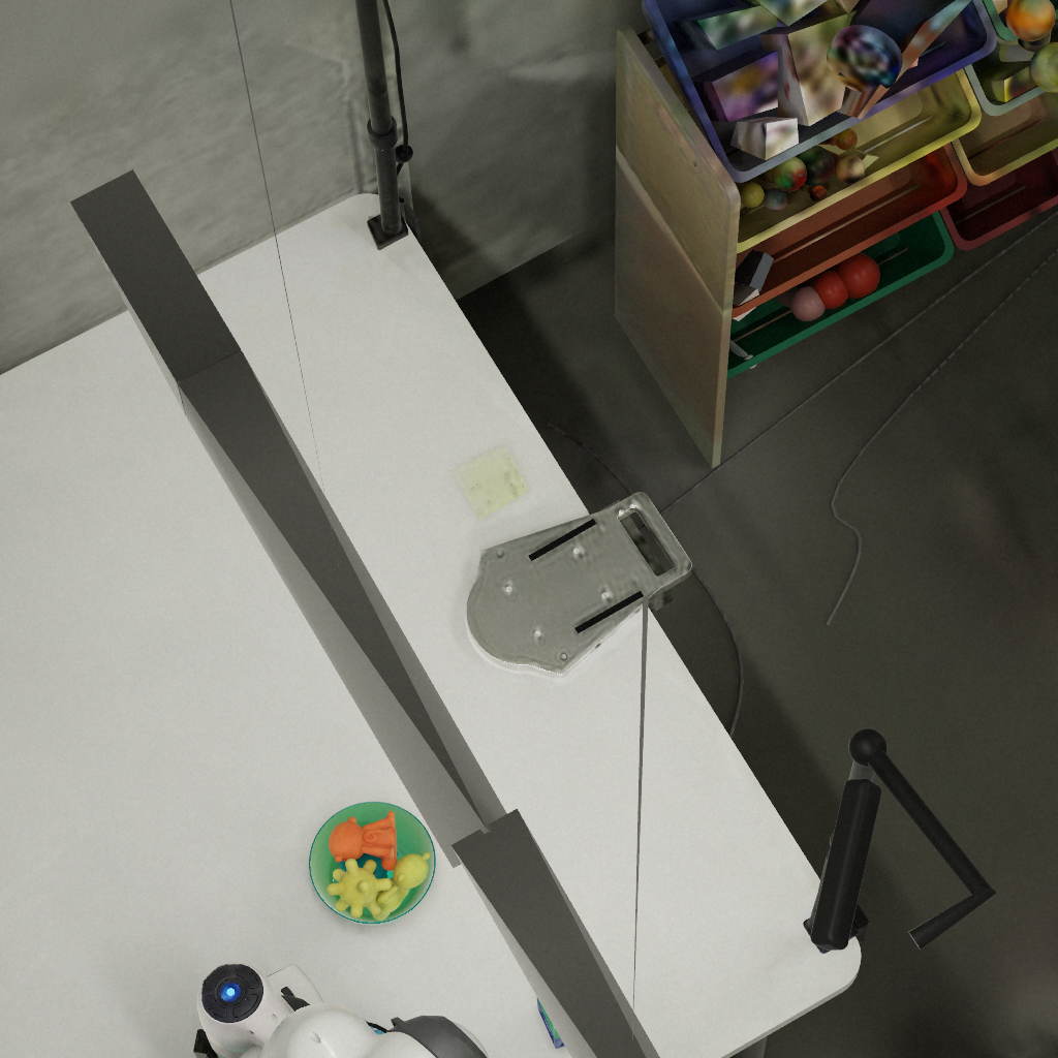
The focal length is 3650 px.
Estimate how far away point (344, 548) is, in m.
2.67
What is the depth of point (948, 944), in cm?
510.4
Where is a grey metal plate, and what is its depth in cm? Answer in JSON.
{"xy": [564, 611], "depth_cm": 448.6}
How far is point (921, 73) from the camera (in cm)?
466.9
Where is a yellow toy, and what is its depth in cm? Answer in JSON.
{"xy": [415, 870], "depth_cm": 431.3}
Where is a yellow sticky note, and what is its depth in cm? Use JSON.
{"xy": [496, 477], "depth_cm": 457.3}
